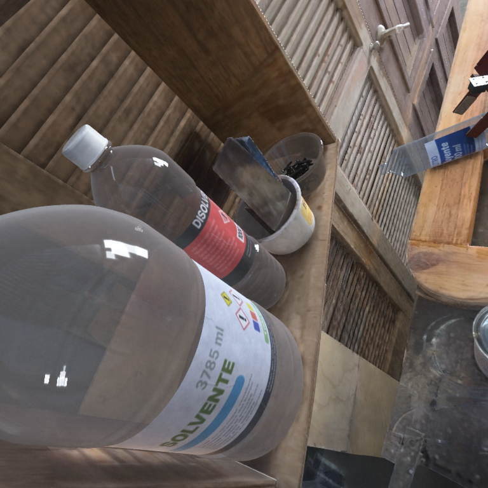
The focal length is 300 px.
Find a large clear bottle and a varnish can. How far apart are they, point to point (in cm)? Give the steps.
Large clear bottle: at (106, 313), depth ~ 14.8 cm
Varnish can: at (478, 348), depth ~ 43.4 cm
Offset in the image plane ~ 43.0 cm
Depth offset = 43.4 - 14.8 = 28.6 cm
Distance = sqrt(offset in the image plane**2 + depth offset**2) = sqrt(43.0**2 + 28.6**2) = 51.6 cm
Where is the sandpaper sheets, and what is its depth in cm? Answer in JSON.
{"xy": [267, 191], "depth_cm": 35.3}
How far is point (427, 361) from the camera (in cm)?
56.4
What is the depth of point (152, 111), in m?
0.47
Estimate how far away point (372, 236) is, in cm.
97.9
